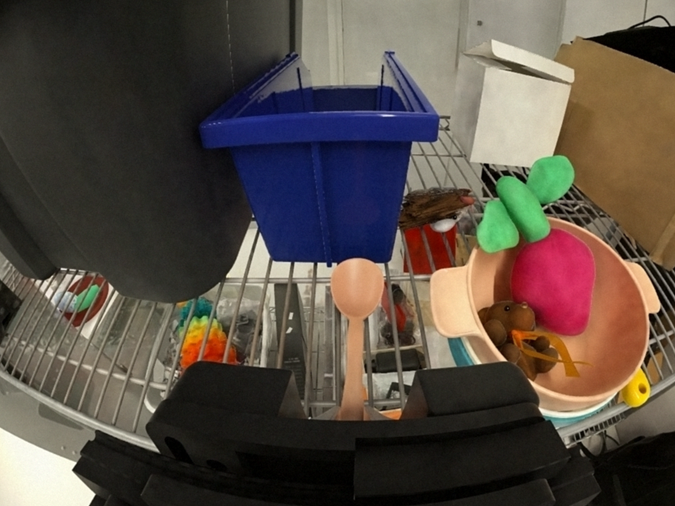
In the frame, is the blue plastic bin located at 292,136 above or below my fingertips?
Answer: Above.
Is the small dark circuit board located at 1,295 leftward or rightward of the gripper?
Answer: Left.
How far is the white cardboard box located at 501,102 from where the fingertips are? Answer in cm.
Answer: Around 37.8 cm.
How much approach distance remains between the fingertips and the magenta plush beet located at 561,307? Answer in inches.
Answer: Around 0.7 in.
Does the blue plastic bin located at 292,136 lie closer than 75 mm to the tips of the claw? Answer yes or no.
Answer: No.
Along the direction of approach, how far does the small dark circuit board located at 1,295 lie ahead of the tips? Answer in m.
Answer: Around 0.032 m.
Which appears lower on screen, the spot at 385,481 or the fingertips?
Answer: The spot at 385,481.
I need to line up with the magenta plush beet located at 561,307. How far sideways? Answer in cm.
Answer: Right: 11.8 cm.
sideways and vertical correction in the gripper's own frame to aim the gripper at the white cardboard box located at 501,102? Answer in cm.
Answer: Right: 19.0 cm; up: 19.4 cm.
